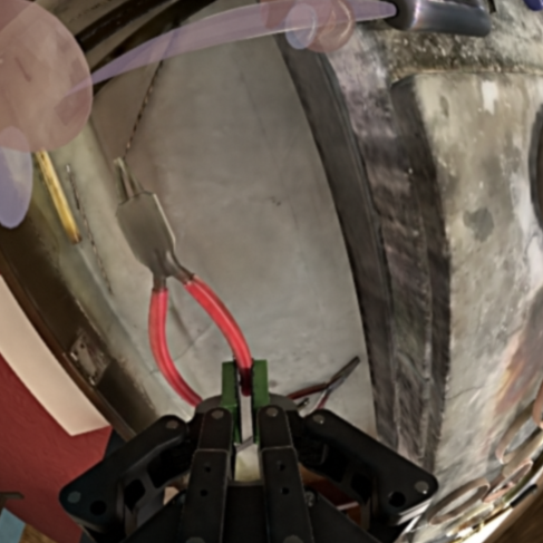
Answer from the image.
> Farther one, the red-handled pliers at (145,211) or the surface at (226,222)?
The surface at (226,222).
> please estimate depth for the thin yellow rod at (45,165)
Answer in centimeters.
22.8 centimeters.
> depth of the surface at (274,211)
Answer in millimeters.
278 millimeters.
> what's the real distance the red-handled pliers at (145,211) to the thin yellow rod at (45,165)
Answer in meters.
0.218 meters.
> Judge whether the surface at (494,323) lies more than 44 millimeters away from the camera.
Yes.
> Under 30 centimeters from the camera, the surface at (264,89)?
Yes.
